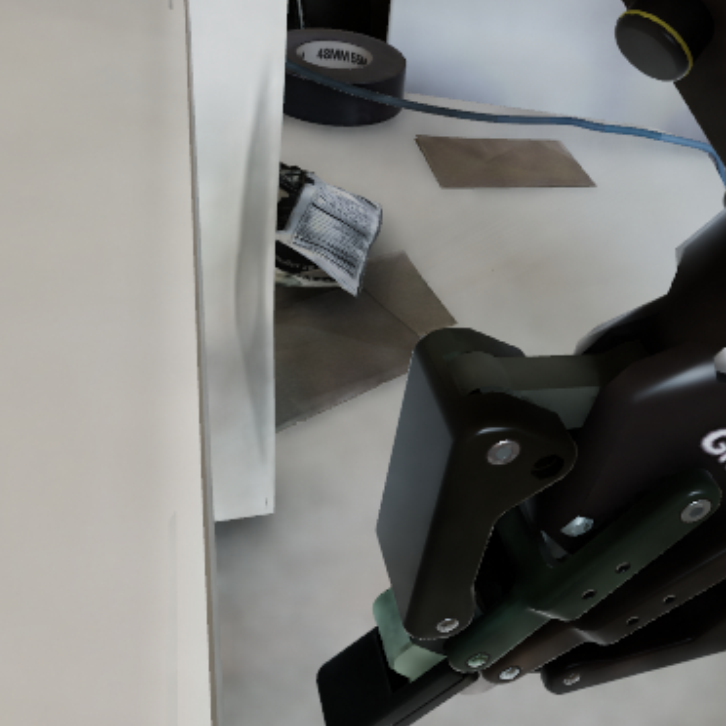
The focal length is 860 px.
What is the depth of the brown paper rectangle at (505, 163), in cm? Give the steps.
Real span ~ 16.7 cm
Edges: (425, 161), (581, 166)
Span in pixels = sqrt((581 - 425)**2 + (166 - 161)**2) = 156 px
Distance from the camera = focal length * real span / span in pixels = 860 * 16.7 / 156 = 92.1 cm
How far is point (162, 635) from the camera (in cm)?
8.8
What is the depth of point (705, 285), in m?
0.150
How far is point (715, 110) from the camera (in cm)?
22.3
